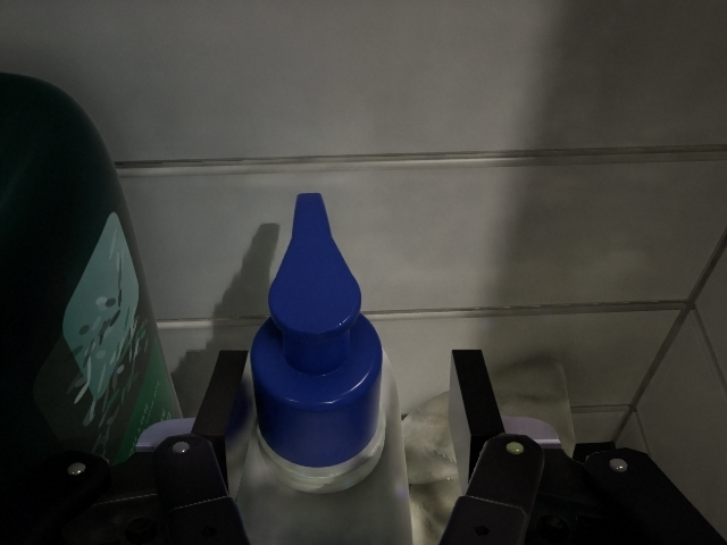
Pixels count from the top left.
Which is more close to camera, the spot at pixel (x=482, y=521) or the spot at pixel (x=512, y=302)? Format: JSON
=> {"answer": "spot at pixel (x=482, y=521)"}
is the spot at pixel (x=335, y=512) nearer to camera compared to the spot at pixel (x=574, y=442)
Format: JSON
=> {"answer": true}
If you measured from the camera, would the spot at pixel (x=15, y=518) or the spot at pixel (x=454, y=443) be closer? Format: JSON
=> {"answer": "spot at pixel (x=15, y=518)"}
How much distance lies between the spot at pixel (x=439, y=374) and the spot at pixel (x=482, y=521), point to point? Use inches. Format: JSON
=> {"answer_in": 7}
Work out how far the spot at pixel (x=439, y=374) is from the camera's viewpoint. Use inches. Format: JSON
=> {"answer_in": 13}
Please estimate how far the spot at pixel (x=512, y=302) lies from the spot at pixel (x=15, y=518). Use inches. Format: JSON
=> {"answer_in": 7}
